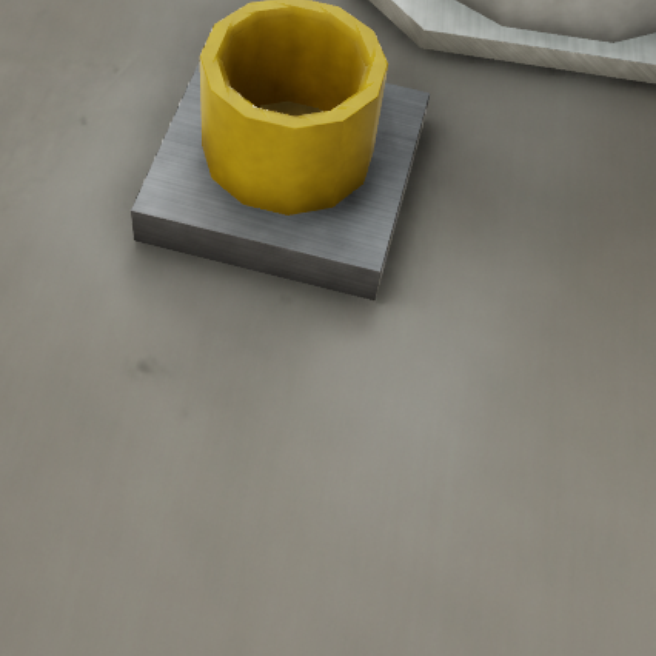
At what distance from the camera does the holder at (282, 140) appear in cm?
23.7 centimeters
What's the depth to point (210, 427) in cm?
23.9 centimeters
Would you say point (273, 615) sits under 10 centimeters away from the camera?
No
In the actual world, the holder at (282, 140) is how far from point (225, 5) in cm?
9.8 centimeters
